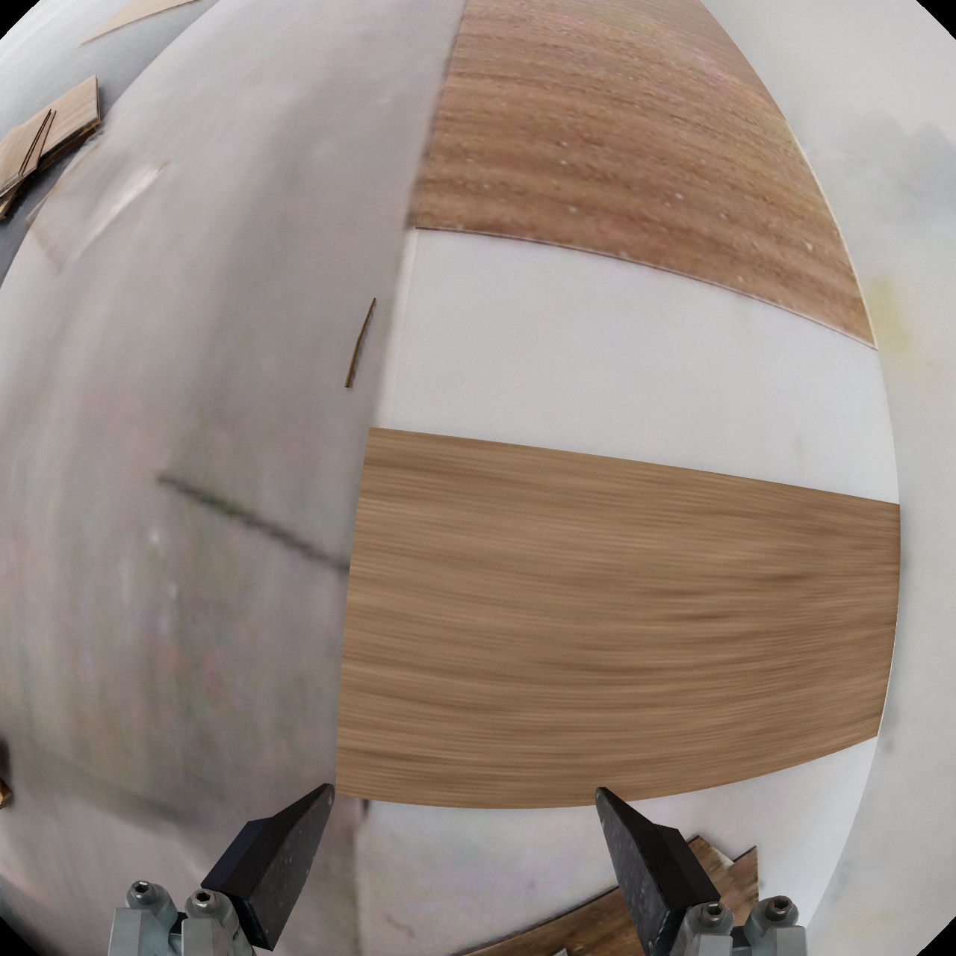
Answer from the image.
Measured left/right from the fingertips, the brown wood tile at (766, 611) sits 14.4 cm right.
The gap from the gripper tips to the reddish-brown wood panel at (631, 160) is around 32.9 cm.
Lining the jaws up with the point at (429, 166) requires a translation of 2.2 cm left and 27.2 cm up.
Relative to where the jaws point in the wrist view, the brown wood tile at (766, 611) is 3.6 cm up.
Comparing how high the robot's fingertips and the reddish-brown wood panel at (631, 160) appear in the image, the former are lower.
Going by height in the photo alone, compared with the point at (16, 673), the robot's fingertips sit lower.
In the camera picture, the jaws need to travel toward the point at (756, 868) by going down.
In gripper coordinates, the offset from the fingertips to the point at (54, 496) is 21.0 cm left, 9.0 cm up and 3.4 cm forward.
